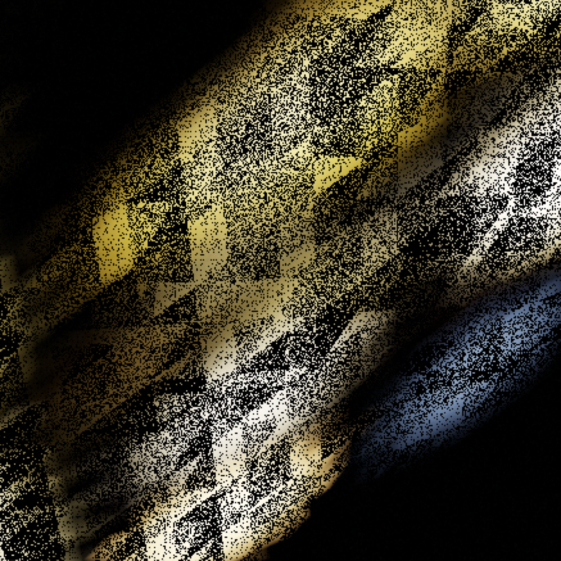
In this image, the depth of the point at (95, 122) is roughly 5 ft.
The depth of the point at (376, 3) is 5 ft.
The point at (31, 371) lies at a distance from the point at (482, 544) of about 1 ft.
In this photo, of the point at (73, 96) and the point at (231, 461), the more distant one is the point at (231, 461).
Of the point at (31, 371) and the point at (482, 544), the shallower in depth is the point at (482, 544).
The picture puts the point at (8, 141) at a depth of 5 ft.
